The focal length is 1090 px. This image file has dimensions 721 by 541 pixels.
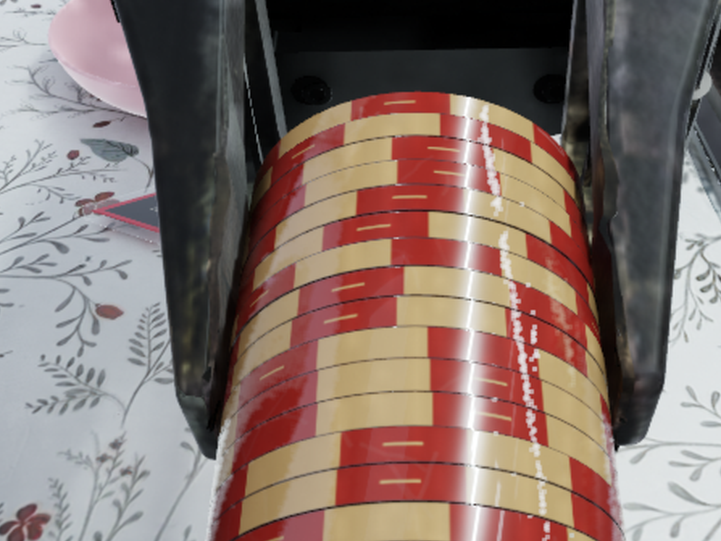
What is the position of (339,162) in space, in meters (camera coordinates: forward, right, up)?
(0.112, -0.002, 0.011)

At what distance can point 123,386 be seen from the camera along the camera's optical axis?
1.209ft

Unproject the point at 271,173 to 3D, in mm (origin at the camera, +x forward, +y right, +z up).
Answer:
(120, -10, 11)

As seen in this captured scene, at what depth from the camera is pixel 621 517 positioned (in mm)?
99

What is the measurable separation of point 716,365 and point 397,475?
0.298 metres

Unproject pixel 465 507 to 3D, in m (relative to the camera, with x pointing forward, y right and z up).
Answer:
(0.086, 0.008, -0.019)

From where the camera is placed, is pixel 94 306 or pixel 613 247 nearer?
pixel 613 247

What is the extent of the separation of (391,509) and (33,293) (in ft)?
1.160

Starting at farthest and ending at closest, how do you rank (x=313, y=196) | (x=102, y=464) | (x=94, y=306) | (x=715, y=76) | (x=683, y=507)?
(x=715, y=76) > (x=94, y=306) > (x=102, y=464) > (x=683, y=507) > (x=313, y=196)

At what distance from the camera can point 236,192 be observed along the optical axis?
0.122 meters

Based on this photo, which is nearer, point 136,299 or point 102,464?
point 102,464

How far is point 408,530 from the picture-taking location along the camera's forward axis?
0.278ft

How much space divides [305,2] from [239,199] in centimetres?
6.3

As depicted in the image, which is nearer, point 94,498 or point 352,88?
point 352,88

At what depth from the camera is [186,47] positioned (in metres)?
0.124

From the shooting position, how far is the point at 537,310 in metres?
0.101

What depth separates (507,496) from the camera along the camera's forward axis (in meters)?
0.088

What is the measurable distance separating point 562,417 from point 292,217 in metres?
0.034

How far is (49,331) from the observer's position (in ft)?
1.299

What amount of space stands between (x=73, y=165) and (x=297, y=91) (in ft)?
1.113

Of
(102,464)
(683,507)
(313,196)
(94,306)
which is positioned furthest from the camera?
(94,306)

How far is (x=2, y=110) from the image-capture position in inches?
21.63

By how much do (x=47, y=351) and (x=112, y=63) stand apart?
236 millimetres
